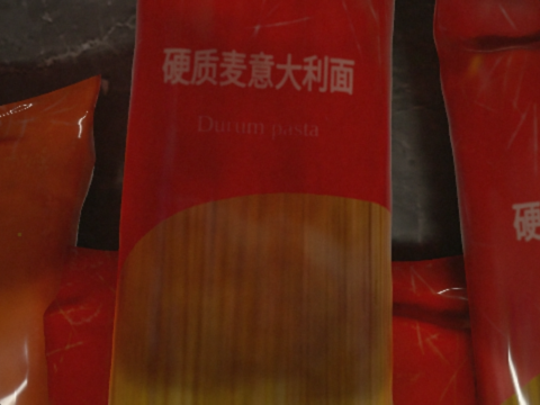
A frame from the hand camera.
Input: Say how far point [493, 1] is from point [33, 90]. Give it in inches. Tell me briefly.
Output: Roughly 6.5 inches.
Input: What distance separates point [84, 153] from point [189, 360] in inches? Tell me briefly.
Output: 3.1 inches
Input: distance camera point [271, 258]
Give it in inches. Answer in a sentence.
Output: Point [271, 258] sits about 4.9 inches away.
